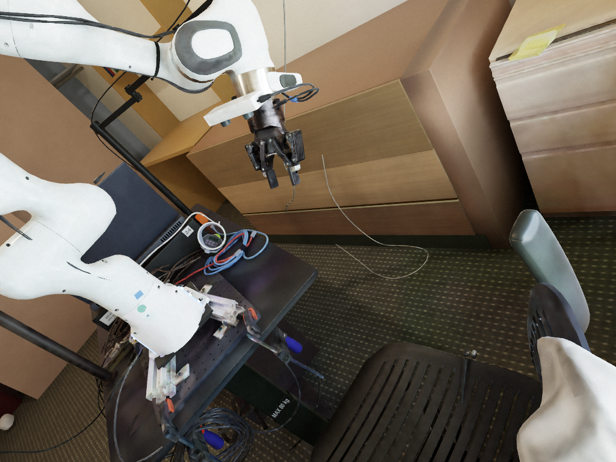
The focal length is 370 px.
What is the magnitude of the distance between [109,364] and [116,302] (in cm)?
43.5

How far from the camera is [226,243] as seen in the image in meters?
1.179

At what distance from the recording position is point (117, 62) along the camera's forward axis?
0.659 metres

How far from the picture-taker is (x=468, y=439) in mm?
692

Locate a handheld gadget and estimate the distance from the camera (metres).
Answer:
(210, 243), 1.181 metres

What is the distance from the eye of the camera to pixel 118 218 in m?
1.110

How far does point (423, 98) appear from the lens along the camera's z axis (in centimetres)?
108.5

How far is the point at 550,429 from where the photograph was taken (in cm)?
28.0

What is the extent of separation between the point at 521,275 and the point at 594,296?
220 mm

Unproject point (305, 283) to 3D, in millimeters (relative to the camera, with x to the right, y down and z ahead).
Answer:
(-5, 118, 821)

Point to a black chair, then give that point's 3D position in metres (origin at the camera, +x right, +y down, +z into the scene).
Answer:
[550, 318], at (0.241, 0.087, 0.364)

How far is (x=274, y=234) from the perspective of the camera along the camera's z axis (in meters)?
2.366

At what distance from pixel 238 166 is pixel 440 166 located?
104.6cm

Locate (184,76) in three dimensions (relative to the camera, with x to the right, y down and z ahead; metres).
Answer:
(-0.222, -0.279, 0.662)

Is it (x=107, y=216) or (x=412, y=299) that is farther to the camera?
(x=412, y=299)

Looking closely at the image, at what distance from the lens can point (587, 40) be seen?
0.900m

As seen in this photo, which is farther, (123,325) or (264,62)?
(123,325)

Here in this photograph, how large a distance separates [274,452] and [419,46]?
1.503 m

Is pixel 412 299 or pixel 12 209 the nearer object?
pixel 12 209
